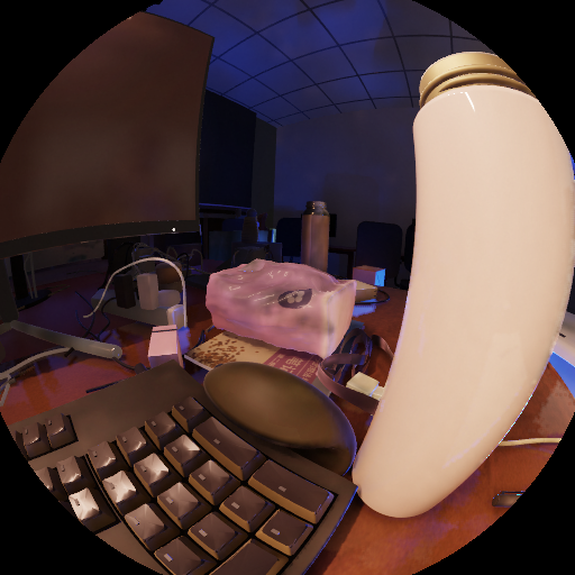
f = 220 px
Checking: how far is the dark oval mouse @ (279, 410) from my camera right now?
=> I'd estimate 4 in.
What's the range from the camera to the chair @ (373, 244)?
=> I'd estimate 69 in.
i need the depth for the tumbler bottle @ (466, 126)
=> 1 in, roughly.
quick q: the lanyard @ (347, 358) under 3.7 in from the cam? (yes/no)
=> no
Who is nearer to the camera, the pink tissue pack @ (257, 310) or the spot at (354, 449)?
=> It's the spot at (354, 449).
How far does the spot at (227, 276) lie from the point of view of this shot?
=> Approximately 9 in.
